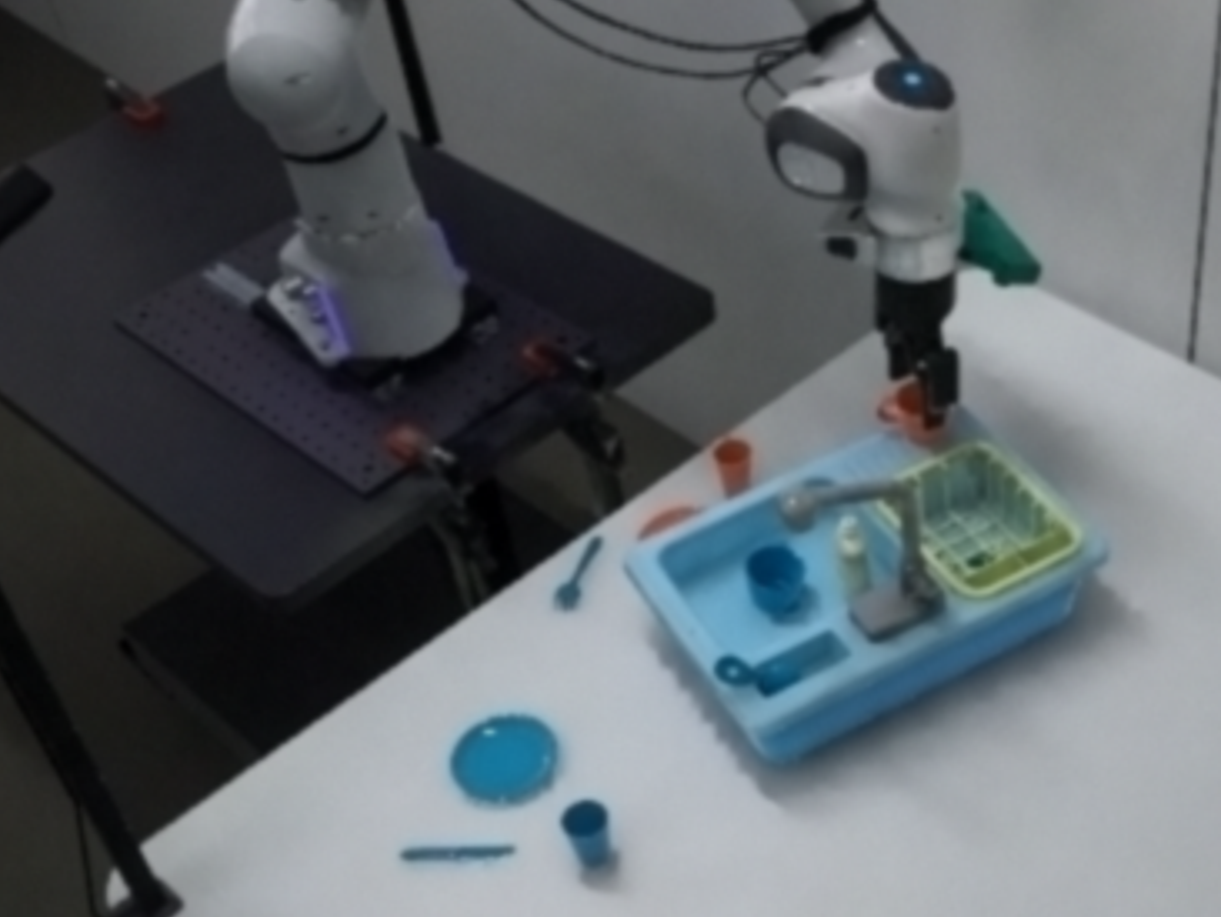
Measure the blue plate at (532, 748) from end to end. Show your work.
Real span ≈ 9.8 cm
Edge pixels: (451, 756), (557, 756)
Span in pixels = 557 - 451 = 106 px
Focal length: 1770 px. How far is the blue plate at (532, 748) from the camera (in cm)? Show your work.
Depth = focal length × real span / span in pixels = 1770 × 9.8 / 106 = 163.6 cm
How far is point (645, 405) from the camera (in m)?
2.97
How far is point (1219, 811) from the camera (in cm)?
155.6
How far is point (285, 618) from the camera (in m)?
2.42
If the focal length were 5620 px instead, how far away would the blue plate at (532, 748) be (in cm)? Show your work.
Depth = focal length × real span / span in pixels = 5620 × 9.8 / 106 = 519.6 cm
